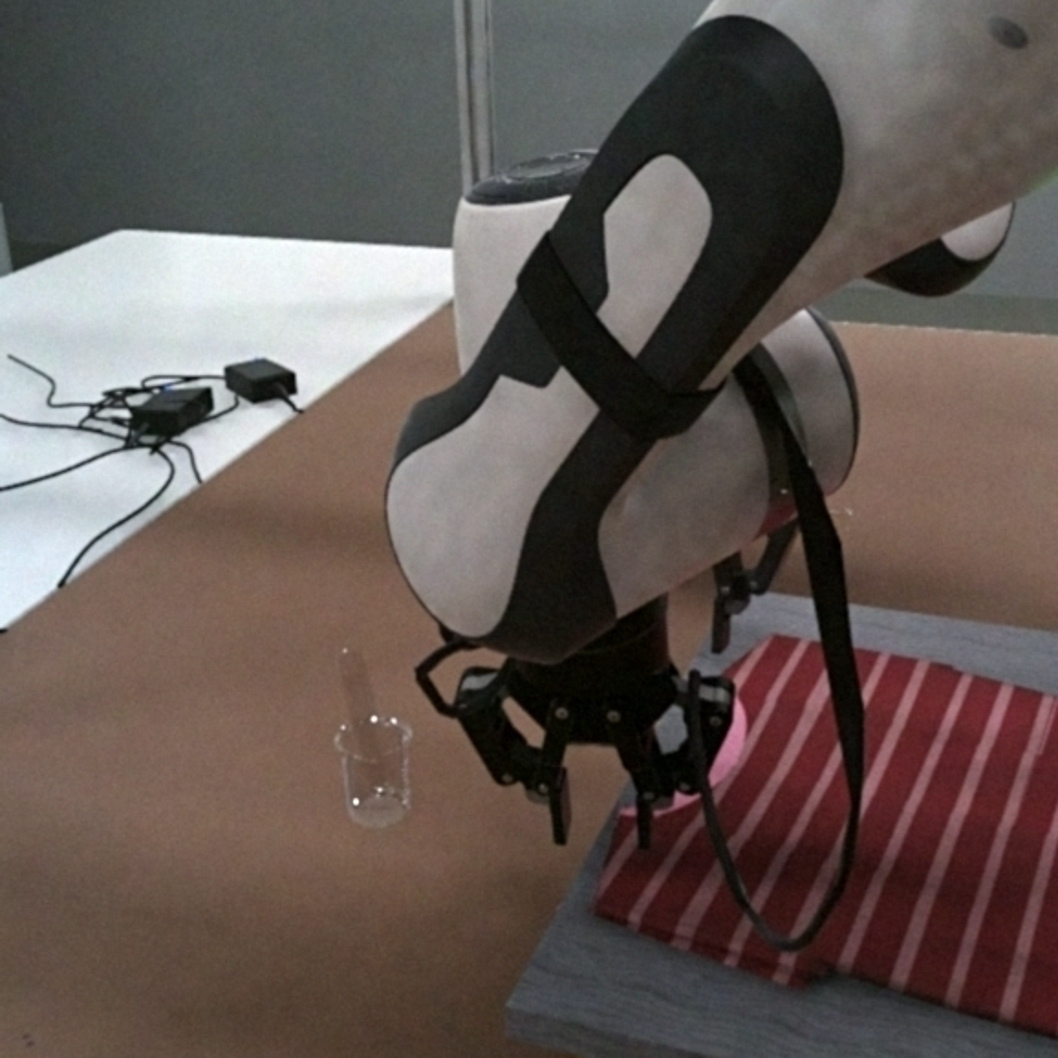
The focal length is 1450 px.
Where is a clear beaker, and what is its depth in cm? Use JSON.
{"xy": [376, 784], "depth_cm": 92.8}
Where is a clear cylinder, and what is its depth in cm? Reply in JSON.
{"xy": [359, 694], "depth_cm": 87.5}
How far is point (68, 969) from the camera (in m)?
0.827
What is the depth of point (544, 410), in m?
0.420
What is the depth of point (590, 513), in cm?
43.4
